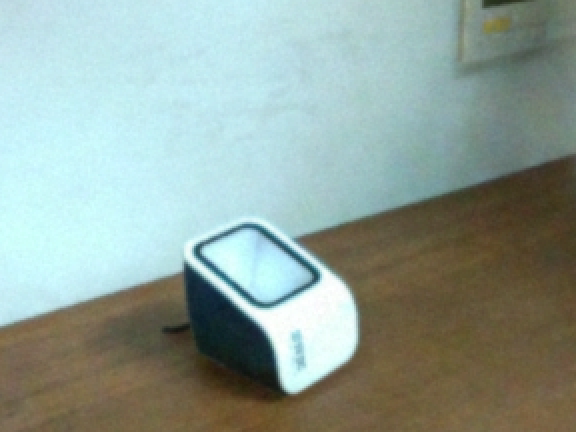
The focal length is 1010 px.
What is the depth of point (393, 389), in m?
0.73
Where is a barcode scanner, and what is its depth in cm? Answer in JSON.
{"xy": [231, 271], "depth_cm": 77.3}
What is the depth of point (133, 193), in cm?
85.5
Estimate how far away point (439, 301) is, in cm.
85.9
